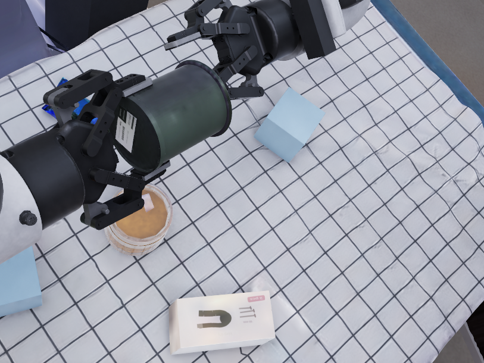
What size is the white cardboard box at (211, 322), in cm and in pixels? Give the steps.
Real span ~ 13.4 cm
Endpoints: (169, 327), (272, 315)
Apparent span = sqrt((272 - 169)**2 + (327 - 315)**2) = 104 px
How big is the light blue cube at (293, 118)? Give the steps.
Real span ~ 9.8 cm
Endpoints: (271, 150), (307, 100)
Apparent span = sqrt((307 - 271)**2 + (150 - 100)**2) = 62 px
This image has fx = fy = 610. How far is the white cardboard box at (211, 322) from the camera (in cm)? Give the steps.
Depth = focal length * real span / apparent span = 610 * 13.4 / 104 = 78.6 cm
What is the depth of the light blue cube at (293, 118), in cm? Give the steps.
Depth = focal length * real span / apparent span = 610 * 9.8 / 62 = 96.4 cm
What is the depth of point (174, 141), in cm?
58.8
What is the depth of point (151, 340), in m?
0.79
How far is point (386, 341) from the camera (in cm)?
88.8
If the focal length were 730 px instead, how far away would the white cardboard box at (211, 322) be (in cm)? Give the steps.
Depth = focal length * real span / apparent span = 730 * 13.4 / 104 = 94.1 cm
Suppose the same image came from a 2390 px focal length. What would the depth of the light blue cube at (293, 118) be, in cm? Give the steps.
Depth = focal length * real span / apparent span = 2390 * 9.8 / 62 = 377.8 cm
